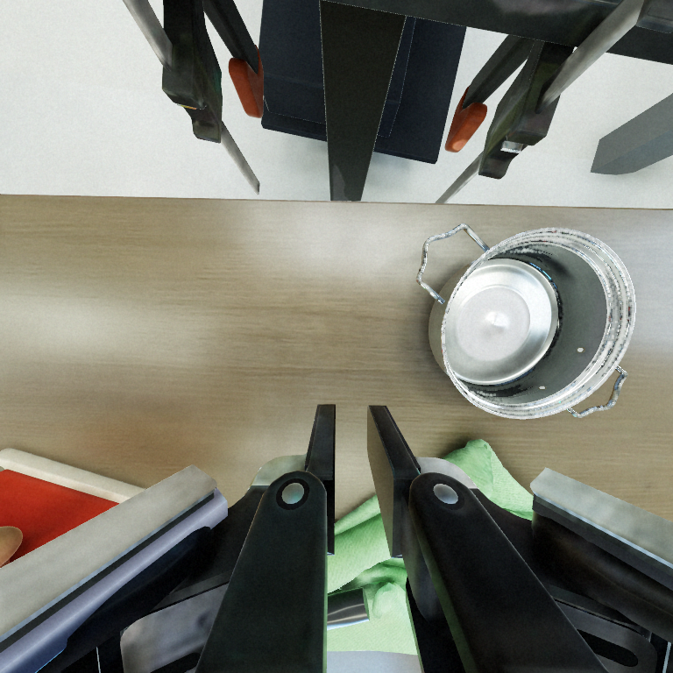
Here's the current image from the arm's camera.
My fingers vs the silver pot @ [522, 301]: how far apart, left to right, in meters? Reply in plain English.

Centering the tool tip on the silver pot @ [522, 301] calls for a sideways translation of 0.115 m to the right.

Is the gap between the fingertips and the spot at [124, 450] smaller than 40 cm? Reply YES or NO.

YES.

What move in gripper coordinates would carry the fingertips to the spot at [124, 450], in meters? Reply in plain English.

Measured from the fingertips in the gripper frame, the spot at [124, 450] lies 0.164 m to the left, 0.055 m down and 0.061 m forward.

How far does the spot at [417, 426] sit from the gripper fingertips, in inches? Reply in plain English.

Distance from the claw tips to the spot at [417, 426] is estimated at 3.5 in.

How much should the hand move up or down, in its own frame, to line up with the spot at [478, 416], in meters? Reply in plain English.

The up/down offset of the spot at [478, 416] from the tool axis, in the gripper frame, is 0.027 m down.

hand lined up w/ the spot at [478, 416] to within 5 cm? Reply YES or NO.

NO.

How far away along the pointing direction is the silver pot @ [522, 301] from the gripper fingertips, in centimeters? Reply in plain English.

The gripper's remaining advance to be level with the silver pot @ [522, 301] is 5.3 cm.

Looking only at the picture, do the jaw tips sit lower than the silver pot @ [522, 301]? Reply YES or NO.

YES.

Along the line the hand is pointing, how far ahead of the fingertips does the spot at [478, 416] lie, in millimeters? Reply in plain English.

Only counting the approach direction, the spot at [478, 416] is forward of the fingertip plane by 60 mm.

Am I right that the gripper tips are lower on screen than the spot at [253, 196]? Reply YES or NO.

YES.

